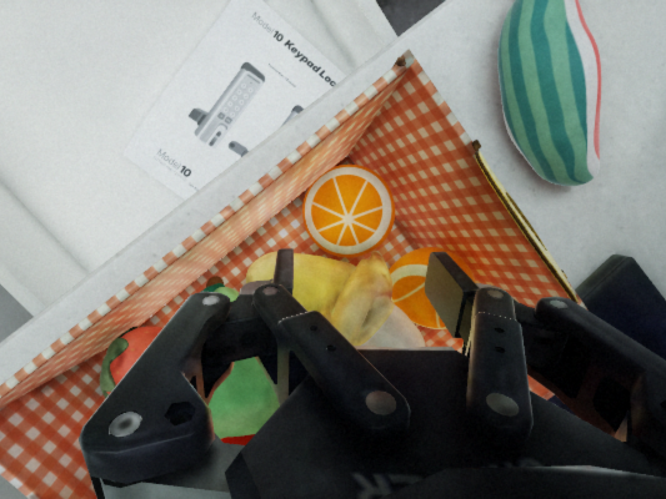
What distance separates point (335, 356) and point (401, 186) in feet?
0.55

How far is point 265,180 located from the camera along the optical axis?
6.17 inches

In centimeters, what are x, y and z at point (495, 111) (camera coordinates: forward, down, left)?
(26.8, -9.8, -11.4)

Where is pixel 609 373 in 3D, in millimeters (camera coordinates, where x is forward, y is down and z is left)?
(104, 34, -74)

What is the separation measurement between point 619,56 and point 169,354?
347 mm

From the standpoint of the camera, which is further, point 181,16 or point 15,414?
point 181,16

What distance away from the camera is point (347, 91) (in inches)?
9.86

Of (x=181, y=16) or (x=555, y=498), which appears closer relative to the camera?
(x=555, y=498)

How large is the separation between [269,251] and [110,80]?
275 mm

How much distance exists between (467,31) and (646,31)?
132mm

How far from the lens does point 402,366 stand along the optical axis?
0.10m

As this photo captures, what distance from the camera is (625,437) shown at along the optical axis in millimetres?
89

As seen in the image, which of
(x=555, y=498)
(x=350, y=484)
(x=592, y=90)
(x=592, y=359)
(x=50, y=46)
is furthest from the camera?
(x=50, y=46)

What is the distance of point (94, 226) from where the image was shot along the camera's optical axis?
388 mm

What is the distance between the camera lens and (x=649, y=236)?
1.003 feet

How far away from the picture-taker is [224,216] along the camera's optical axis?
157mm

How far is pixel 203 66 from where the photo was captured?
370mm
